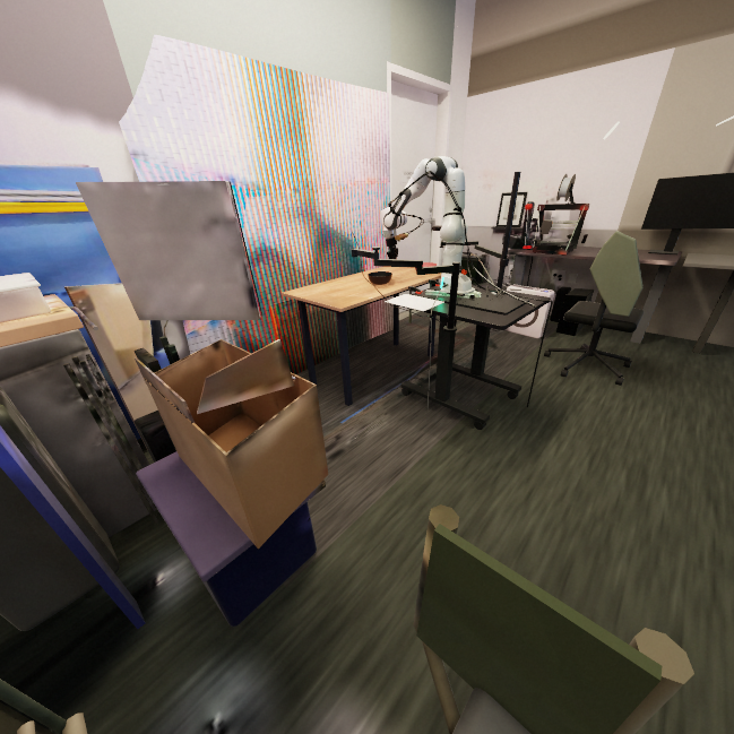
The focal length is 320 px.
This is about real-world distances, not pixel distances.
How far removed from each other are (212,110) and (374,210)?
4.633 ft

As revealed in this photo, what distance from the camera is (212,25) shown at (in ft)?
5.81

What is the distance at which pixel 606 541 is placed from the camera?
1.28 meters

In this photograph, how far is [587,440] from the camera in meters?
1.81

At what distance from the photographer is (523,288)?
3.07m

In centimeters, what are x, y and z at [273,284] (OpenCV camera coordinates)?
(-67.8, -58.5, 234.2)

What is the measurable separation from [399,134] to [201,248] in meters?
2.79

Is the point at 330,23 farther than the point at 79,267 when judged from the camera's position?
Yes

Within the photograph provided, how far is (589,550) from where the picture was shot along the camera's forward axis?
1.25 m

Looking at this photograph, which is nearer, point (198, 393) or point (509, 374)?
point (198, 393)

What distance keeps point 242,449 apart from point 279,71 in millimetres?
2438

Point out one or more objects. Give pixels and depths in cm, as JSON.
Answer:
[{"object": "filament printer", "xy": [538, 245], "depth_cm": 302.3}]

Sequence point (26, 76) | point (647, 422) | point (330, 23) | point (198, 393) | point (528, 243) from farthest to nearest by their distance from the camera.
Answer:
point (528, 243), point (330, 23), point (647, 422), point (26, 76), point (198, 393)

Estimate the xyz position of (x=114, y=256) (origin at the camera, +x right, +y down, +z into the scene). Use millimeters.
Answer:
(-951, -412, 1231)

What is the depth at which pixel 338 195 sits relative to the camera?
258.8 cm

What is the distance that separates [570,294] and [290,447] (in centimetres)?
321.9

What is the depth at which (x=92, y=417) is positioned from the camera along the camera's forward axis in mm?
1232

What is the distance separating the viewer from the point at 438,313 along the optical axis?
1781 mm
